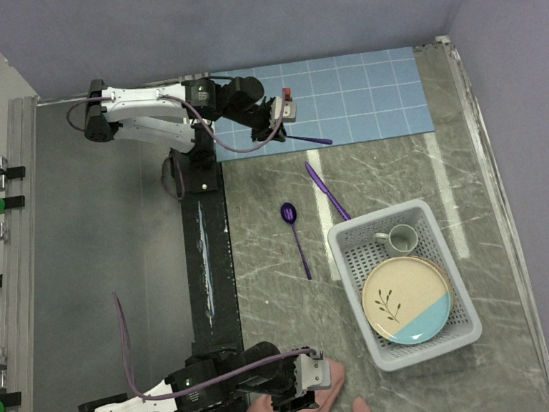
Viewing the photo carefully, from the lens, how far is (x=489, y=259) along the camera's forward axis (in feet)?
4.297

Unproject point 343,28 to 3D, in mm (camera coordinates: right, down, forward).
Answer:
(198, -508, 1444)

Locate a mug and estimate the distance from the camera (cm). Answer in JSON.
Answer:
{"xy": [397, 247], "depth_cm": 131.8}

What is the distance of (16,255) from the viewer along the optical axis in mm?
1360

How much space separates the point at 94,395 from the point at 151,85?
2.888ft

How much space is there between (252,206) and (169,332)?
393 mm

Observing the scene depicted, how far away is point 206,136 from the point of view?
128.6 cm

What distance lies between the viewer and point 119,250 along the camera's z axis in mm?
1346

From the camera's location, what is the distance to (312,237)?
4.410ft

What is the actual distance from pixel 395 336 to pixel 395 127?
587mm

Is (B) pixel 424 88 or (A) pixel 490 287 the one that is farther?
(B) pixel 424 88

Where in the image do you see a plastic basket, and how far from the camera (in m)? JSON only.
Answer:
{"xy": [387, 355], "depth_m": 1.189}

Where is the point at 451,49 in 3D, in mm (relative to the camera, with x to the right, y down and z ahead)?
(538, -475, 1529)

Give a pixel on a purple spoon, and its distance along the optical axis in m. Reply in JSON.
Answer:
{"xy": [289, 215], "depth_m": 1.364}

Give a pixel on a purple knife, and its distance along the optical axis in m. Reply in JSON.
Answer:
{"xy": [344, 215], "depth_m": 1.356}

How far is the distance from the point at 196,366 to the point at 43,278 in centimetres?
73.2

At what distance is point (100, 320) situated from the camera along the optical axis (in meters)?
1.287

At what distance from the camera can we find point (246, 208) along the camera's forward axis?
137.7 cm

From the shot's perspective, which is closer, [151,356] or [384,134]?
[151,356]

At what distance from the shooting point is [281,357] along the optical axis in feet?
2.504

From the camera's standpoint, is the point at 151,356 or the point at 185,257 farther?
the point at 185,257
